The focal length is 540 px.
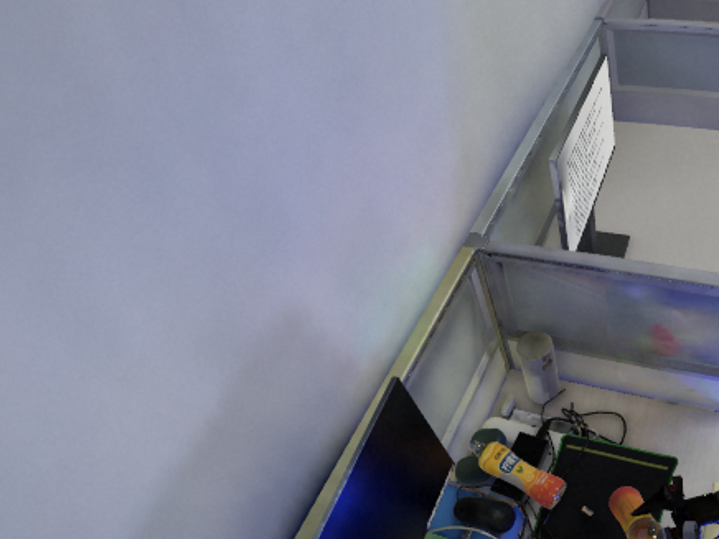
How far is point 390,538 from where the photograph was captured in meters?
0.775

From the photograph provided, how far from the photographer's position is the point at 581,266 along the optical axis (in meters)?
0.963

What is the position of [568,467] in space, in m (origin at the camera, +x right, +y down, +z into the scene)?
(0.444, 0.433, 1.053)

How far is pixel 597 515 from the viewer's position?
0.951m

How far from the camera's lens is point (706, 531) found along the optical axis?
0.866 m

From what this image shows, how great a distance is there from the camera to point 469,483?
1.123 meters

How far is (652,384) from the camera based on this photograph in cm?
110.7

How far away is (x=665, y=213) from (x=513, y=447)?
0.977 meters

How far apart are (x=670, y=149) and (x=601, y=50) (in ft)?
1.514

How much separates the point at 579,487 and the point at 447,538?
31.1 centimetres

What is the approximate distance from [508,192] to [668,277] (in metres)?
0.440

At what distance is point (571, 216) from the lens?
1.172m

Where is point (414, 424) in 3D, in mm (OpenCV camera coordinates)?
(82, 241, 811)

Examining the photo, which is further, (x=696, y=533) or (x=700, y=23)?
(x=700, y=23)

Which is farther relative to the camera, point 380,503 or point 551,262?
point 551,262

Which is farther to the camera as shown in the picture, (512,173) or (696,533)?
(512,173)

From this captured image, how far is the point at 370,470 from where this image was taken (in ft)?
2.350
